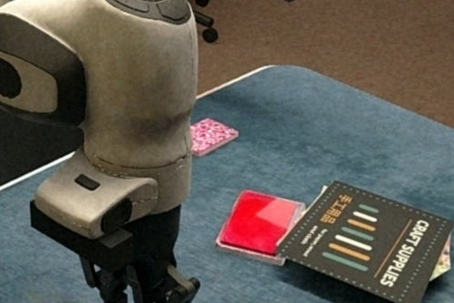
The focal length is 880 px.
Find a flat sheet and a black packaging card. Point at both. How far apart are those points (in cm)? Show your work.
Flat sheet: pixel (438, 270), depth ≈ 102.6 cm
Black packaging card: pixel (336, 230), depth ≈ 105.7 cm
Difference in the image plane ≈ 12.6 cm
Depth difference = 105.7 − 102.6 = 3.1 cm
Distance = √(difference in the image plane² + depth difference²) = √(12.6² + 3.1²) = 13.0 cm
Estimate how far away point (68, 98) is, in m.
0.668
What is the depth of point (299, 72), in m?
1.496
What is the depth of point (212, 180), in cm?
117.0
